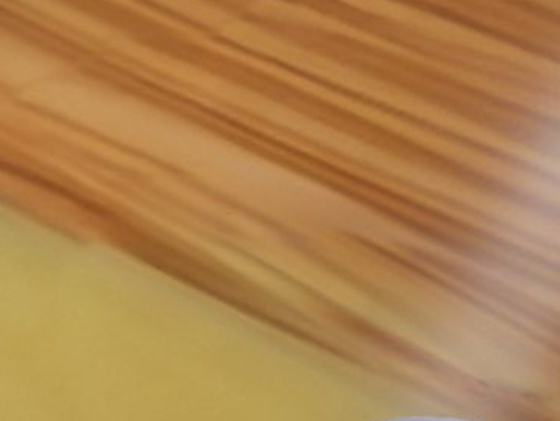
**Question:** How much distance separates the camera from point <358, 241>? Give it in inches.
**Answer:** approx. 11.2 in

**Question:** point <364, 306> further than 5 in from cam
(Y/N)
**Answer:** Y

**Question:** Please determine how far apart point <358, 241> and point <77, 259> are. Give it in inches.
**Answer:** approx. 3.4 in

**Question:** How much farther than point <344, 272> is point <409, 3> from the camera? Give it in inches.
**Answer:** approx. 2.4 in

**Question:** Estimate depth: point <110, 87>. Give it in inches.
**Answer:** approx. 12.3 in

